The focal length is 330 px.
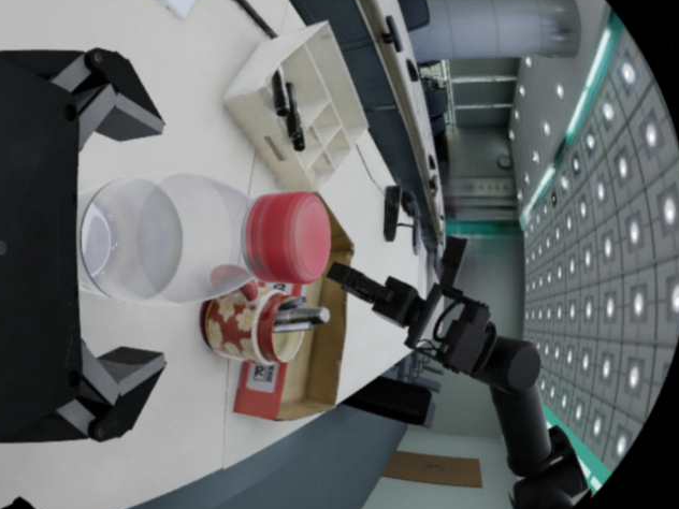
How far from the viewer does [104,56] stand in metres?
0.078

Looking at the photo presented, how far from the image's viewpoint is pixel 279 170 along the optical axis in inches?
19.00

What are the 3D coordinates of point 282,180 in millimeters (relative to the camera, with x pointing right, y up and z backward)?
(-91, 117, -506)

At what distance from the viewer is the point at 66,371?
5.7 centimetres

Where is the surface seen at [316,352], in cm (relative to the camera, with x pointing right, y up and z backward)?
(-4.4, -19.3, -62.1)

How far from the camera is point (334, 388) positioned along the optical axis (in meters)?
0.589

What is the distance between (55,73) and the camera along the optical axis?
2.42 inches

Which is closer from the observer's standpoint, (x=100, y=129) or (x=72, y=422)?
(x=72, y=422)

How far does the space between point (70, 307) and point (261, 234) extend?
61 millimetres

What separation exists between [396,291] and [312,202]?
35.4 cm

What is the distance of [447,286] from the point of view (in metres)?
0.438

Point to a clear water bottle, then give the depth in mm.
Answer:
(170, 212), 104 mm

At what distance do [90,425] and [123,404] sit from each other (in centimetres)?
1.8

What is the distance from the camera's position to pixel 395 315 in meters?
0.430

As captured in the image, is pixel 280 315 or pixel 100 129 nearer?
pixel 100 129

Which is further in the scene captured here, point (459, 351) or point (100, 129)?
point (459, 351)

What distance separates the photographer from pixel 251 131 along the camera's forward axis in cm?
41.3

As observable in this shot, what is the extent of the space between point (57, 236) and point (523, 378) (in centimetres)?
48.8
